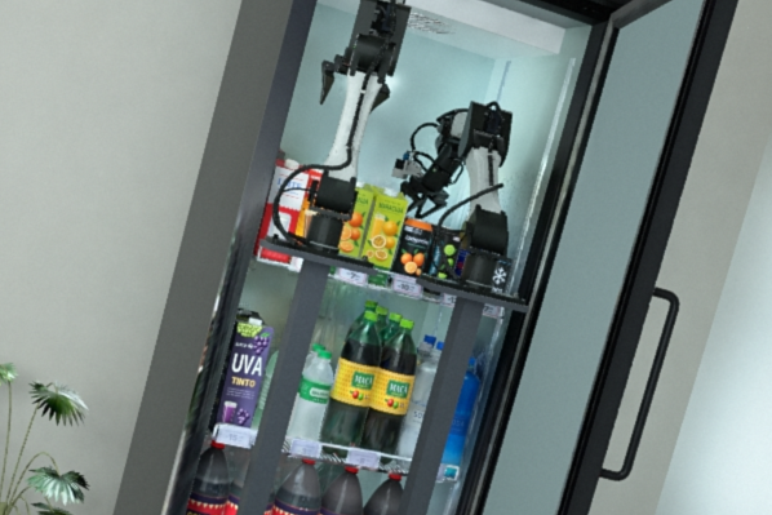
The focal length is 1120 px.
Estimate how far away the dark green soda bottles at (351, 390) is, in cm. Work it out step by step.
Actual size ≈ 27.9 cm
Opposite edges: (338, 445), (369, 320)
Size in pixels = sqrt((369 - 338)^2 + (445 - 320)^2) = 129 px
Depth = focal length * actual size / size in pixels = 1120 * 27.9 / 129 = 242.2 cm
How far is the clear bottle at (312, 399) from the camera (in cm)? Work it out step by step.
Actual size ≈ 17.6 cm
Opposite edges: (302, 438), (323, 358)
Size in pixels = sqrt((323 - 302)^2 + (438 - 358)^2) = 83 px
Depth = focal length * actual size / size in pixels = 1120 * 17.6 / 83 = 237.5 cm
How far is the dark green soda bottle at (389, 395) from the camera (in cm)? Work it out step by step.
Actual size ≈ 27.9 cm
Opposite edges: (377, 451), (406, 327)
Size in pixels = sqrt((406 - 377)^2 + (451 - 327)^2) = 127 px
Depth = focal length * actual size / size in pixels = 1120 * 27.9 / 127 = 246.0 cm
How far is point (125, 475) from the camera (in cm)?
276.3
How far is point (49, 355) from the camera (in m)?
2.808
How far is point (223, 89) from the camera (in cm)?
265.9
